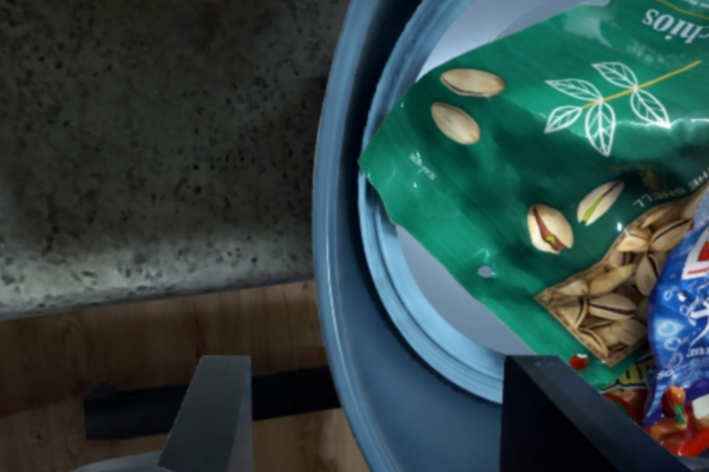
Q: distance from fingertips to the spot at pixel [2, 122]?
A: 20.6 cm
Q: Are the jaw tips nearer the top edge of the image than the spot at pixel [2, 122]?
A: no
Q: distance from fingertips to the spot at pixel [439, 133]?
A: 15.8 cm
